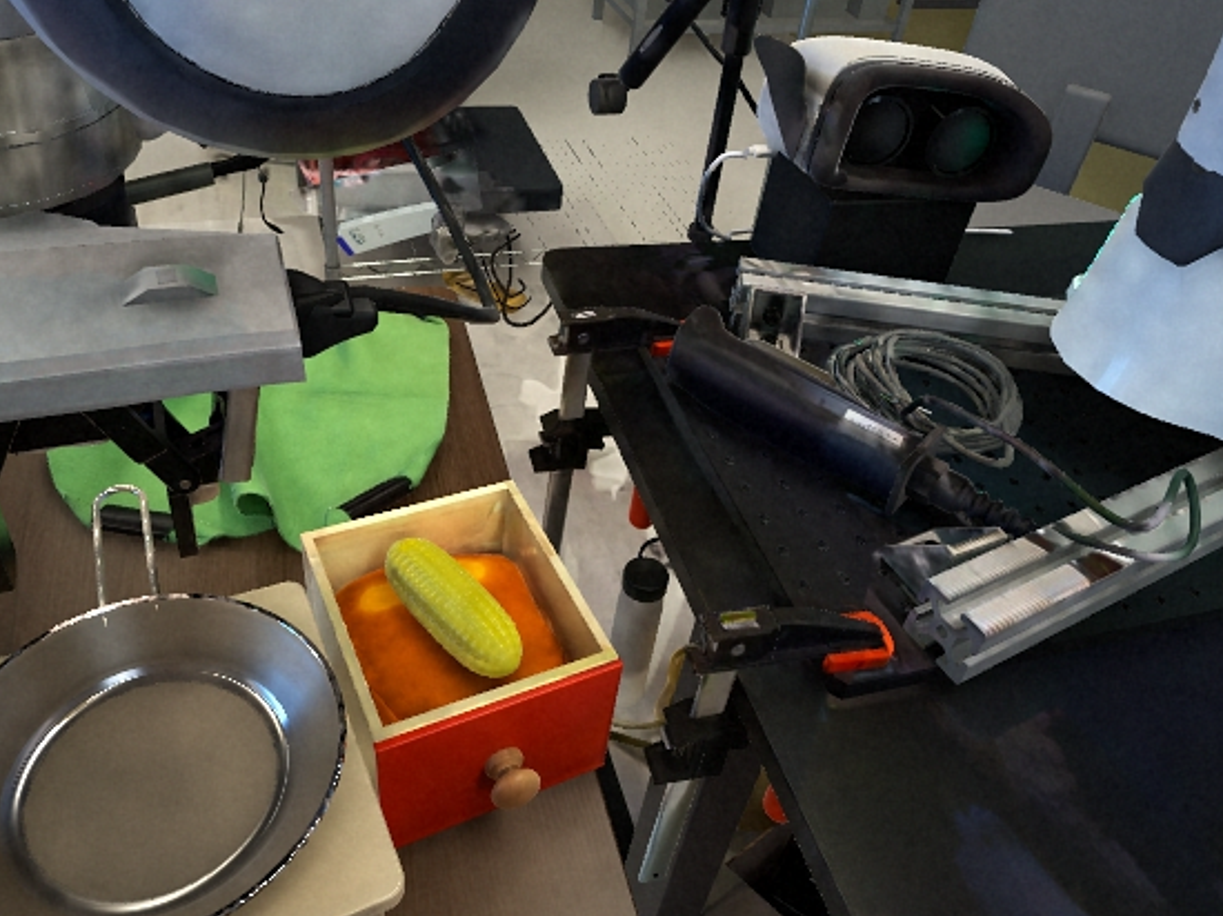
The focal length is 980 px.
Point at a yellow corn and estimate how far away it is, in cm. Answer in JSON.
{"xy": [481, 648], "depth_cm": 44.2}
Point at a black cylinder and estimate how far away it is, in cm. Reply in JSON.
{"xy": [861, 454], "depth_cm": 57.3}
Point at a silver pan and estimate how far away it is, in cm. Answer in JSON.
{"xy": [179, 821], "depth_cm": 34.5}
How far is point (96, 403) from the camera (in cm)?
24.3
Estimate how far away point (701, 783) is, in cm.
78.2
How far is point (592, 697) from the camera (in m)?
0.45
